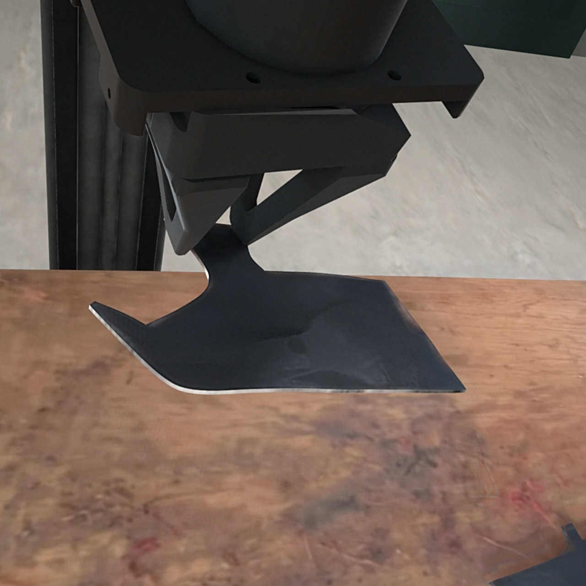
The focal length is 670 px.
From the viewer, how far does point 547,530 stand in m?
0.27

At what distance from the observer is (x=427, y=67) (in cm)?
17.9

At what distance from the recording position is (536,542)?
0.26 m

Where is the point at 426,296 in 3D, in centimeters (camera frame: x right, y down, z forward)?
(7.1, 0.2, 35.4)

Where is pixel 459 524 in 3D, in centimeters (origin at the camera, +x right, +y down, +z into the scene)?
(6.5, 9.1, 26.1)

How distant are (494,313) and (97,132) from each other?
13.25 inches

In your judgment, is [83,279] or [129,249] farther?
[129,249]

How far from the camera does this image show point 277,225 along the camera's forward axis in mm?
233

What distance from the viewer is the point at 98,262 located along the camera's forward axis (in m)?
0.62

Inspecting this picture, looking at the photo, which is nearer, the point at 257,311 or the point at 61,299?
the point at 257,311

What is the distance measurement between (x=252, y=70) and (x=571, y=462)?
232 mm

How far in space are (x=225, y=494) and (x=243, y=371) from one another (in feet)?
0.25

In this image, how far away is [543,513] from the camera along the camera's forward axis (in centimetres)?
27.4

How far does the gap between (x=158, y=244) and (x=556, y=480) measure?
42.3 cm

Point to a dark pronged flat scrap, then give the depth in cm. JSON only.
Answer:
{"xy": [326, 335], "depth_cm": 21.8}

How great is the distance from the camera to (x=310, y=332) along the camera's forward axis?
0.713ft

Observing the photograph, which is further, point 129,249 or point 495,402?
point 129,249

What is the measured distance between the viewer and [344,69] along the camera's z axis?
0.537ft
